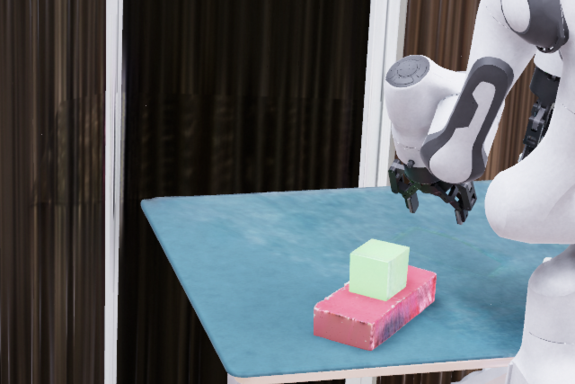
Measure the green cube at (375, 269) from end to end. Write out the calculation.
Real span ≈ 9.8 cm
Opposite edges: (349, 267), (406, 272)
Span in pixels = √((406 - 349)² + (272 - 267)²) = 57 px
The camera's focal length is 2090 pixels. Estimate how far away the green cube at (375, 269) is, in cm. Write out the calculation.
Distance from the camera = focal length × real span / span in pixels = 2090 × 9.8 / 57 = 359.3 cm
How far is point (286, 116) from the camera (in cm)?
406.9
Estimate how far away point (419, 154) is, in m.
3.23
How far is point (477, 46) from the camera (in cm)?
297.2
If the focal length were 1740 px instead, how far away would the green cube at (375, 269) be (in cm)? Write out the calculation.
Distance from the camera = focal length × real span / span in pixels = 1740 × 9.8 / 57 = 299.2 cm
